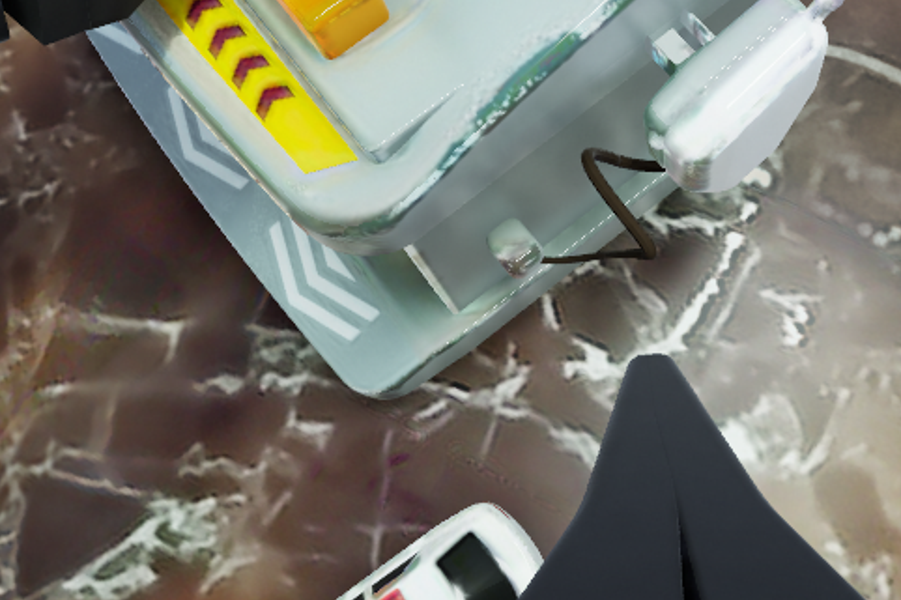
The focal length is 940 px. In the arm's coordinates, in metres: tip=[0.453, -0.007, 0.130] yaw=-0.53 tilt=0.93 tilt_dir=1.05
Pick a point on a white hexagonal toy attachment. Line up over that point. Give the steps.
White hexagonal toy attachment: pixel (756, 57)
Going straight down, the gripper lands at: (622, 482)
Offset right in the picture ≈ 0.028 m
Offset up in the picture ≈ 0.084 m
Picture right, in the arm's axes = (cos(yaw), sin(yaw)) = (cos(-0.53), sin(-0.53)) = (0.863, -0.506)
Picture up, in the arm's axes = (-sin(yaw), cos(yaw)) = (0.506, 0.863)
Move = offset right × picture right + offset up × picture up = 0.028 × (0.863, -0.506) + 0.084 × (0.506, 0.863) = (0.067, 0.058) m
New position = tip + move = (0.453, -0.007) + (0.067, 0.058) = (0.520, 0.051) m
Length of the move = √(0.067² + 0.058²) = 0.089 m
Already lined up (within 0.02 m)? 0.089 ≥ 0.02, so no
